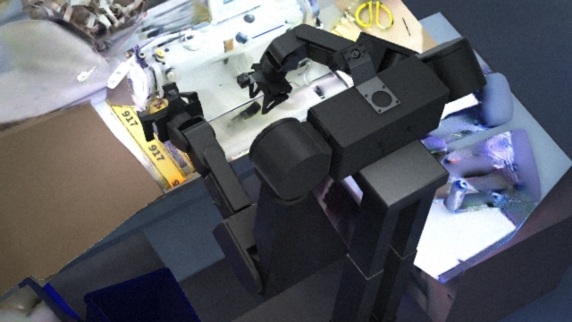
Calculate the distance from pixel (1, 191) to the small bottle at (455, 201). Use a full sentence.
Answer: In the real scene, pixel (1, 191) and the small bottle at (455, 201) are separated by 1.16 meters, point to point.
What is the true 3D distance from the yellow handled scissors at (376, 4) to pixel (426, 78)? Use a full sentence.
Answer: distance from the yellow handled scissors at (376, 4) to pixel (426, 78) is roughly 0.93 meters
How far into the scene is the yellow handled scissors at (376, 4), counting from the camera? Use a full sentence.
Answer: From where the picture was taken, the yellow handled scissors at (376, 4) are about 3.03 meters away.
Find the depth of pixel (135, 5). Use a full sentence.
Answer: The photo places pixel (135, 5) at a depth of 2.96 meters.
Along the viewing direction, how far away is the small bottle at (455, 201)? Use a full sentence.
Answer: The depth at the small bottle at (455, 201) is 2.91 meters.
Range to pixel (411, 51)? Use a full sentence.
Answer: The range from the camera to pixel (411, 51) is 2.54 meters.
Let me know how far beyond pixel (426, 78) pixel (265, 75) sits along the viewing direction. Use a full sentence.
Answer: From the viewpoint, pixel (265, 75) is farther than pixel (426, 78) by approximately 0.54 meters.
